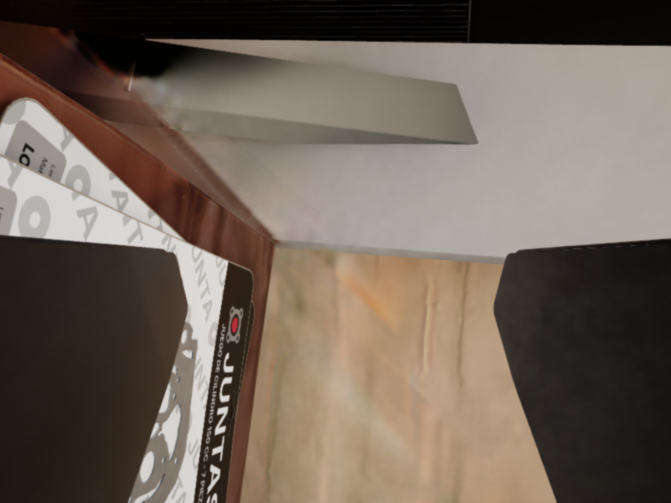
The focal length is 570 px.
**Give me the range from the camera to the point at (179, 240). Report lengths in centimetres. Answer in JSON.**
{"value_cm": 36.4}

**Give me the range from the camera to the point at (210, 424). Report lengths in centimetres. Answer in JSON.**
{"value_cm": 44.2}

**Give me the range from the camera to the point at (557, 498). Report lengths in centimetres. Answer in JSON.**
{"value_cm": 6.5}

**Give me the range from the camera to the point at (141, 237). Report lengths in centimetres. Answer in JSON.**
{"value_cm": 31.7}

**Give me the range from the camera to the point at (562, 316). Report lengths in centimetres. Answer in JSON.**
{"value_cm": 6.2}

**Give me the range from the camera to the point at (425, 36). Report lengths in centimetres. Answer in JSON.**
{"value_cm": 78.7}

